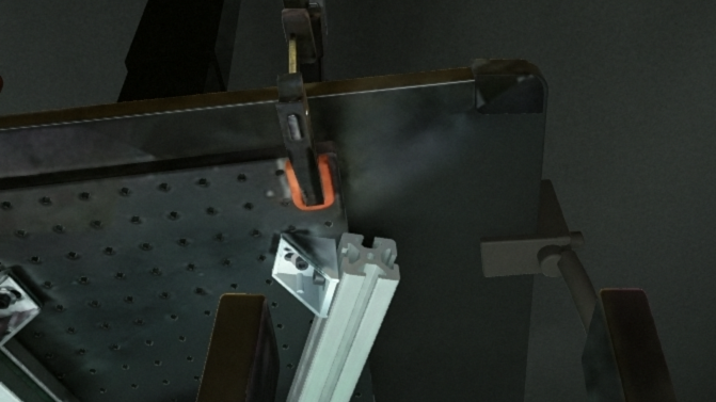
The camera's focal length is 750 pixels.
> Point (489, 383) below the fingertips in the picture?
Yes.
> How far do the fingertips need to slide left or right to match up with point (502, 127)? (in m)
0.059 meters to the right, approximately.
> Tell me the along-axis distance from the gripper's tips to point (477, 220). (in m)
It's 0.300 meters.
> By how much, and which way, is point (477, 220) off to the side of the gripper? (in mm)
Best guess: 47 millimeters to the right.
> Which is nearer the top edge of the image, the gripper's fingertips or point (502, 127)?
Point (502, 127) is nearer the top of the image than the gripper's fingertips.
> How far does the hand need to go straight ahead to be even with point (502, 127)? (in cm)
30.8 centimeters or so.
